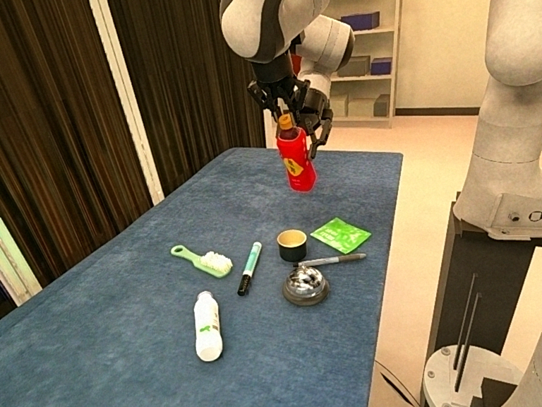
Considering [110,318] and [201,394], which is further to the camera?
[110,318]

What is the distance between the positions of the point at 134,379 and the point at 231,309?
0.575ft

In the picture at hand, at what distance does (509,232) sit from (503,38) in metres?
0.354

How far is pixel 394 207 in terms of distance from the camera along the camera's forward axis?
2.690ft

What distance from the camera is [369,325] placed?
0.528 meters

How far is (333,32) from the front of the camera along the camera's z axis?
759 mm

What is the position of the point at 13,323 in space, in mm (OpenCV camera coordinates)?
(-461, 216, 615)

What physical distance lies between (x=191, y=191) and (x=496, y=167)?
2.485 feet

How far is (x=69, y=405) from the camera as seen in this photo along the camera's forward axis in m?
0.467

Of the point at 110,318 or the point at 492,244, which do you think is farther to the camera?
the point at 492,244

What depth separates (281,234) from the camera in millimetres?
699

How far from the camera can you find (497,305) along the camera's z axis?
0.753m

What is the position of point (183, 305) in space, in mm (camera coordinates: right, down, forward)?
(-156, 181, 609)

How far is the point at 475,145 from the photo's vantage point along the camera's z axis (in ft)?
2.186

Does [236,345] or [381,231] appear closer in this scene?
[236,345]

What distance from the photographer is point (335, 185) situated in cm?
95.2

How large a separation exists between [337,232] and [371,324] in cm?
24.5
